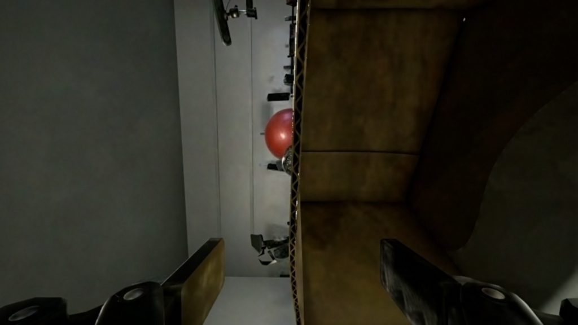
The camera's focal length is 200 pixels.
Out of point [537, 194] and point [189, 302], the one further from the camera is point [537, 194].
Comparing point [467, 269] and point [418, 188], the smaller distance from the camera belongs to point [467, 269].
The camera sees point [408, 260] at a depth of 71 millimetres.
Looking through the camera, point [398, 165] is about 305 millimetres away.
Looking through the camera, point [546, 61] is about 153 millimetres away.
